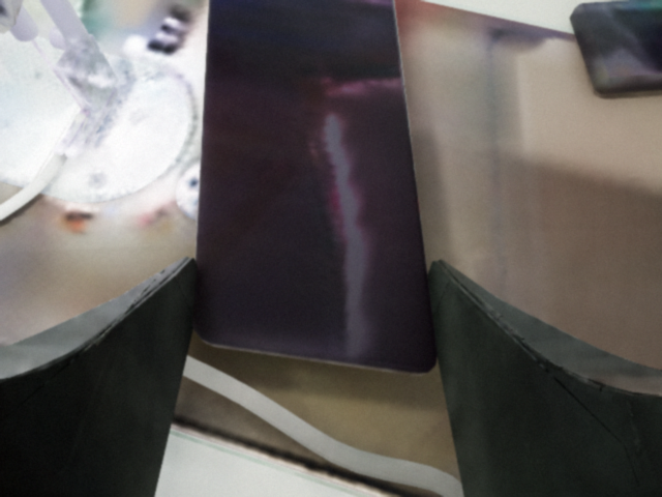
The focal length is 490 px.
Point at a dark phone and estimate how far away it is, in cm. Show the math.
Pixel: (328, 259)
Endpoints: (198, 187), (416, 187)
Size in the image = 416 - 198 = 218 px
Real size: about 7.0 cm
Distance from the camera = focal length * real size / size in the image = 490 * 7.0 / 218 = 15.7 cm
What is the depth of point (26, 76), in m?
0.184
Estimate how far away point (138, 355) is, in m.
0.104
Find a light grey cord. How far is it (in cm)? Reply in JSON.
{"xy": [201, 374], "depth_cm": 14.0}
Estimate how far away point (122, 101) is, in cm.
18.0
